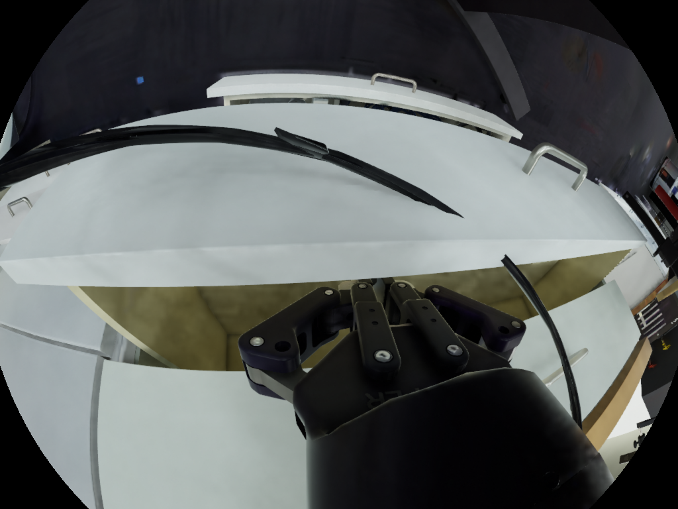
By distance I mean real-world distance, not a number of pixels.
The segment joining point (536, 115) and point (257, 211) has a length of 118.0 cm.
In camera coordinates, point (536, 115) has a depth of 66.9 cm.
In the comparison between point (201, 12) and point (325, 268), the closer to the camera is point (325, 268).
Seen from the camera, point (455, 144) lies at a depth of 14.1 cm.
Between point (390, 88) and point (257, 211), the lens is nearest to point (257, 211).
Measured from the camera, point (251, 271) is 6.9 cm away.
